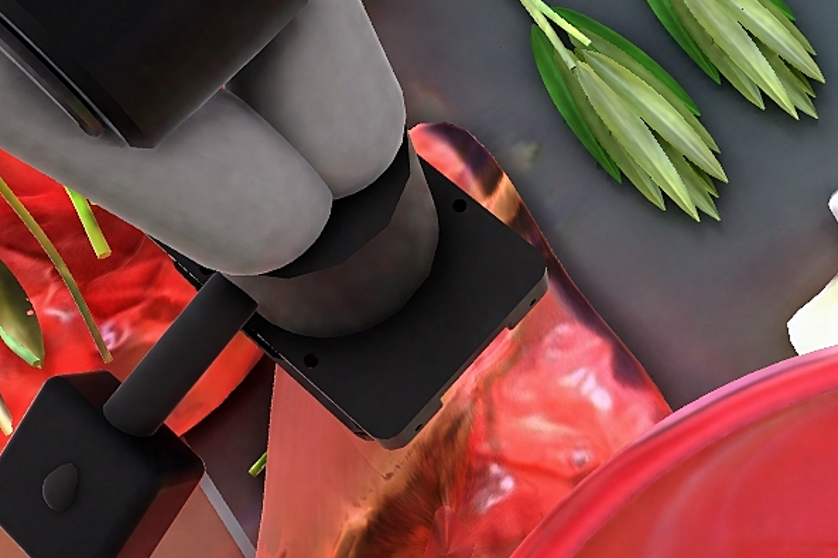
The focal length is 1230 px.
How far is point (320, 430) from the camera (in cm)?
44.0
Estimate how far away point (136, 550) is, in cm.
30.5
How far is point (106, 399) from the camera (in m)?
0.31
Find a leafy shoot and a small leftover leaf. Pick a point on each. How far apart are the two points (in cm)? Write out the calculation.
Leafy shoot: pixel (614, 96), depth ≈ 49.2 cm
Small leftover leaf: pixel (2, 298), depth ≈ 43.4 cm
Gap in the image plane ≈ 23.1 cm
Depth gap = 49.2 − 43.4 = 5.8 cm
Distance = √(gap in the image plane² + depth gap²) = √(23.1² + 5.8²) = 23.8 cm
